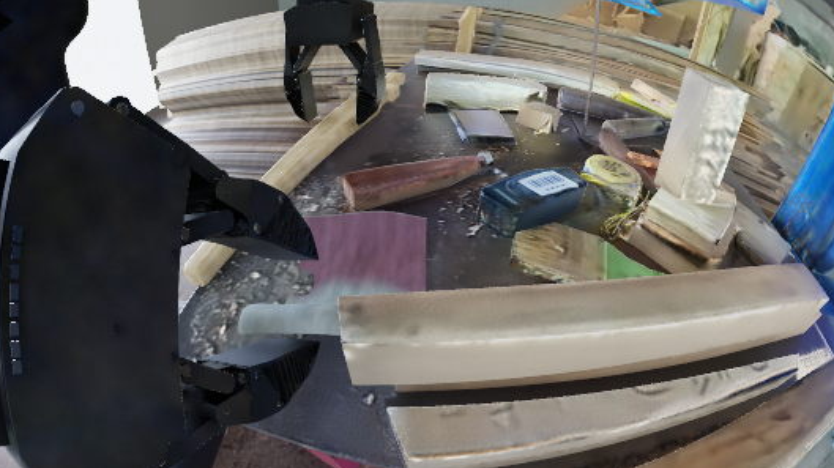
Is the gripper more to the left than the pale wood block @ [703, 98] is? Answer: Yes.
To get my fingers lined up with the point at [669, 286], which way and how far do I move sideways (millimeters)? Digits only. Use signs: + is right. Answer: 196
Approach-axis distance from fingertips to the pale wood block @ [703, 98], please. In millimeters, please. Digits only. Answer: 52
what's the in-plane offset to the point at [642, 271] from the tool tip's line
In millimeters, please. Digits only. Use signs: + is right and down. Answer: 223, -21
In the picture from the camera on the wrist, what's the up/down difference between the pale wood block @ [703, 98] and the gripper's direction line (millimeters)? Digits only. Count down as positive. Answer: -155
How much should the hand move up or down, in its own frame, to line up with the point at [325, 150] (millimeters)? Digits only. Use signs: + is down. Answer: -155
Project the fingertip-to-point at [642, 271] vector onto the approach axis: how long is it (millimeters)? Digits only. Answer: 101
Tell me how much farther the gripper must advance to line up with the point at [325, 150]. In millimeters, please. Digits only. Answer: 153
